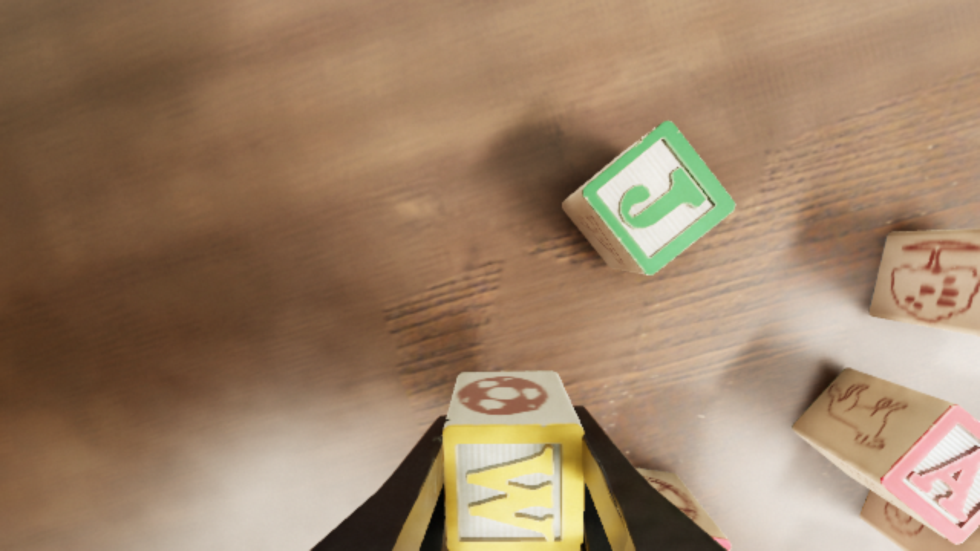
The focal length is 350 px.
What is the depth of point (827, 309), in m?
0.124
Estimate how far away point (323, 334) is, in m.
0.128
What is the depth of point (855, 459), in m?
0.105
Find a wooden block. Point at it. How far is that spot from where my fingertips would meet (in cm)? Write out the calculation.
Where the fingertips would meet: at (510, 434), depth ≈ 9.4 cm
Wooden block: at (539, 485), depth ≈ 7.6 cm
Ahead = object depth - fingertip depth = 7.6 - 9.4 = -1.8 cm
Right of the fingertips ≈ 0.5 cm
Down from the fingertips ≈ 0.3 cm
Total distance = sqrt(ahead^2 + right^2 + down^2) = sqrt((-1.8)^2 + 0.5^2 + 0.3^2) = 1.9 cm
